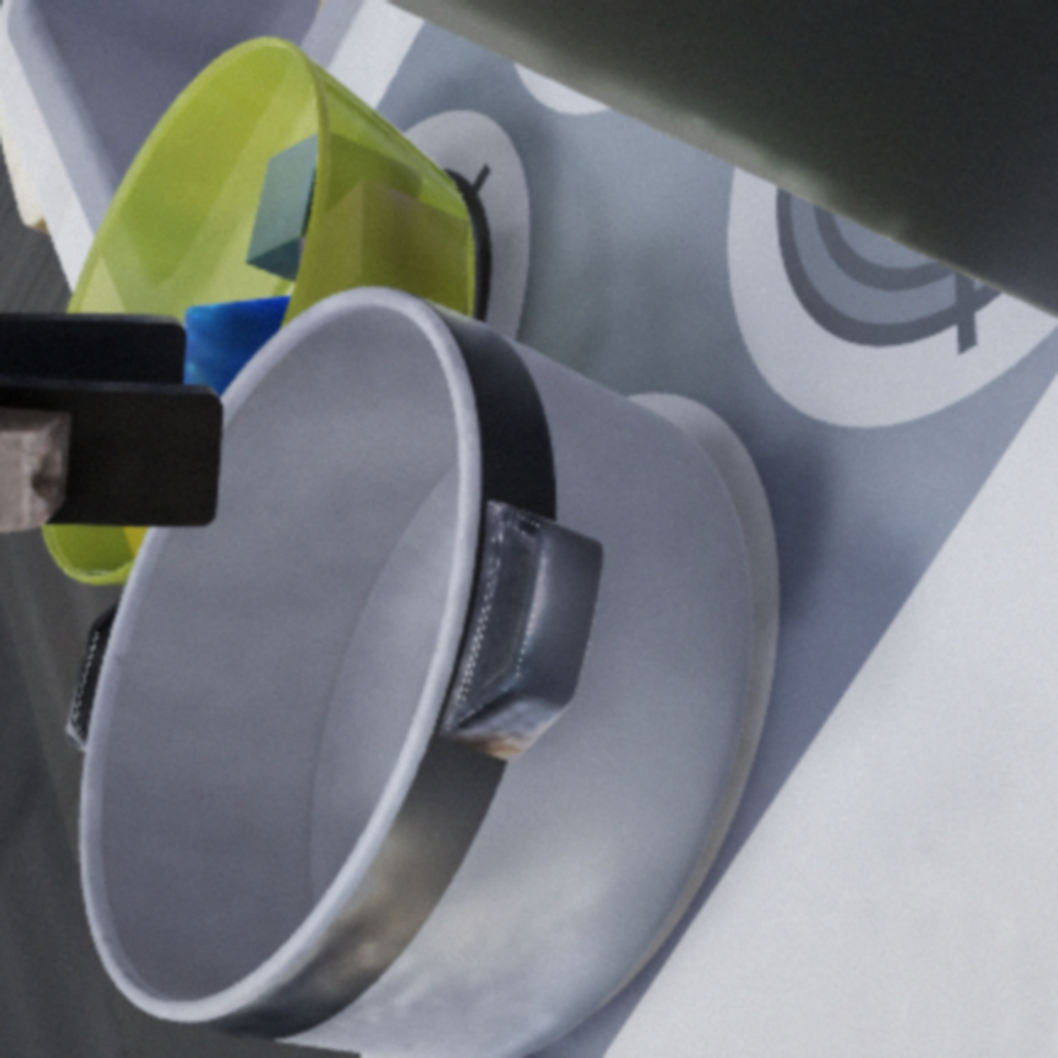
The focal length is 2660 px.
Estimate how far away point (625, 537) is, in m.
0.411
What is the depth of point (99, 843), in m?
0.468
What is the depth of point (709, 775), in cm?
41.4
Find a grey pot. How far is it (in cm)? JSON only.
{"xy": [429, 679], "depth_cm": 38.5}
